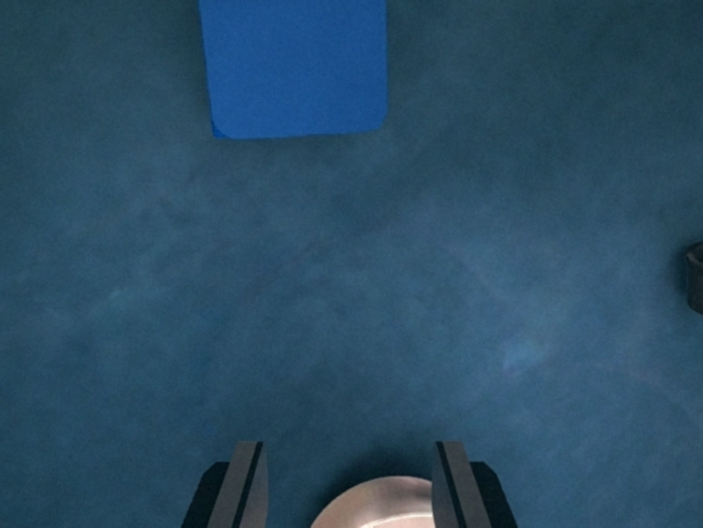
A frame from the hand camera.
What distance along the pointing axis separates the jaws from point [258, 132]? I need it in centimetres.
7.6
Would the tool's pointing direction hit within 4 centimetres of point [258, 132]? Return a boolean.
false
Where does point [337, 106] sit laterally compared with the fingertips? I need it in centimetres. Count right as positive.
-0.4
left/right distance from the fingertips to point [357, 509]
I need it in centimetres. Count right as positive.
+0.3
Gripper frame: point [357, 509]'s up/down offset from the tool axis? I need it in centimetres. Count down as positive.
+9.3
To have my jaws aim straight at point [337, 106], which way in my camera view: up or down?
up
